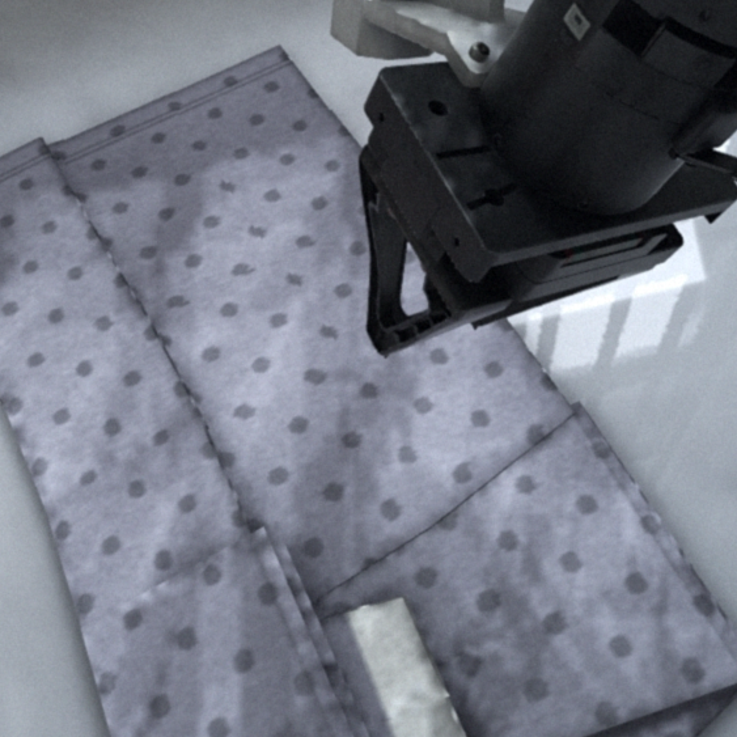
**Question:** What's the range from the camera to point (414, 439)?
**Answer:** 386 mm

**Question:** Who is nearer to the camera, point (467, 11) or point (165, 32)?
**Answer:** point (467, 11)

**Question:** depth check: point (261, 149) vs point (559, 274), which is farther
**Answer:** point (261, 149)

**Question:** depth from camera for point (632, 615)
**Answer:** 339 mm

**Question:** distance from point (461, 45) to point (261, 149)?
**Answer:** 245 mm

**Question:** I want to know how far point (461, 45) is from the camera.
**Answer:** 247 mm

